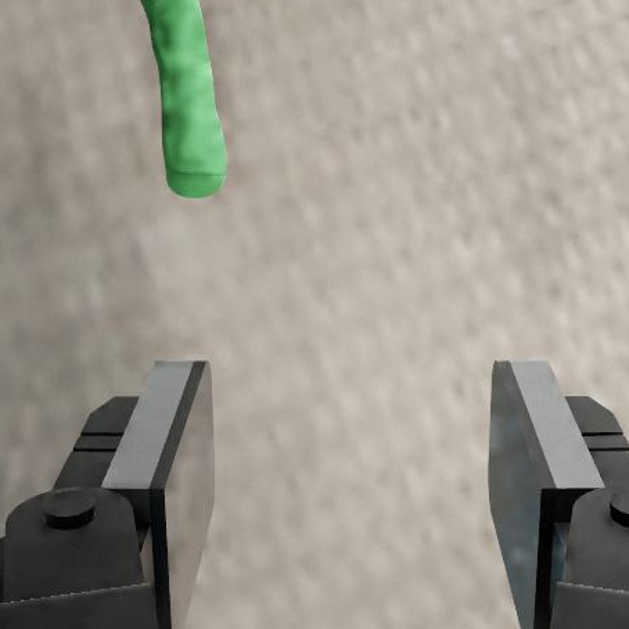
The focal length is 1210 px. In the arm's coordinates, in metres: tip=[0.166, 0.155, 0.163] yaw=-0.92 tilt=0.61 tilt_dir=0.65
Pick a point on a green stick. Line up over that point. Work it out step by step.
Green stick: pixel (178, 29)
Where the gripper would land: (350, 522)
Gap right in the image: about -0.039 m
Gap up in the image: about 0.107 m
Image right, in the arm's axes = (cos(yaw), sin(yaw)) = (cos(-0.92), sin(-0.92)) = (0.606, -0.796)
Image up, in the arm's axes = (-sin(yaw), cos(yaw)) = (0.796, 0.606)
Move = gap right * image right + gap up * image up = -0.039 * (0.606, -0.796) + 0.107 * (0.796, 0.606) = (0.062, 0.096) m
Target = tip + move = (0.166, 0.155) + (0.062, 0.096) = (0.228, 0.251) m
Length of the move = sqrt(0.062^2 + 0.096^2) = 0.114 m
Already lined up (within 0.02 m)? 0.114 >= 0.02, so no
